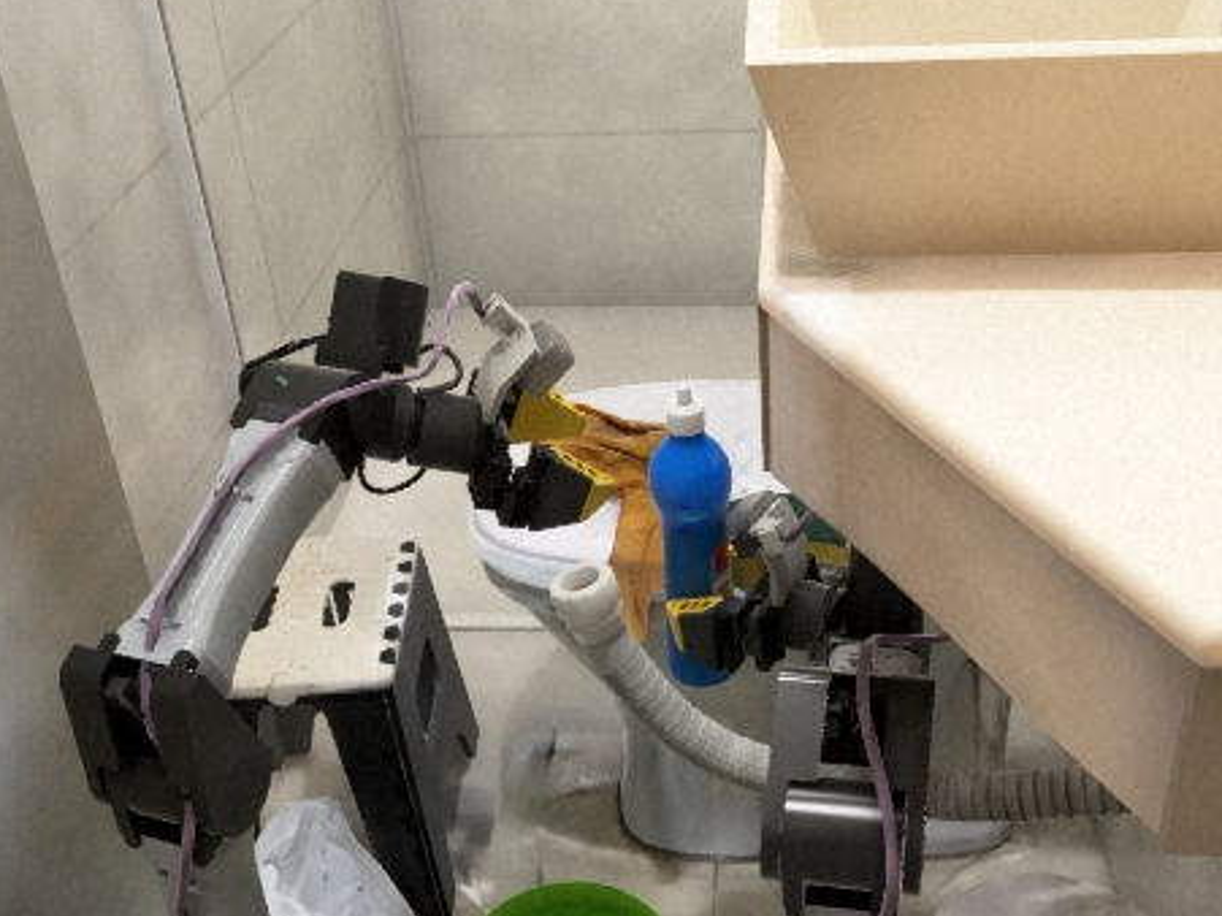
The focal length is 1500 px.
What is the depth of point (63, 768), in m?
1.179
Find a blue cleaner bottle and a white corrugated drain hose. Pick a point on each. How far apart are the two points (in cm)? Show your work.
Blue cleaner bottle: pixel (697, 532), depth ≈ 118.1 cm
White corrugated drain hose: pixel (686, 735), depth ≈ 111.5 cm
Offset in the image plane ≈ 15.3 cm
Depth offset = 118.1 − 111.5 = 6.6 cm
Total distance = √(offset in the image plane² + depth offset²) = √(15.3² + 6.6²) = 16.7 cm
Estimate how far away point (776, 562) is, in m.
1.161
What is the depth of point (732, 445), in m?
1.520
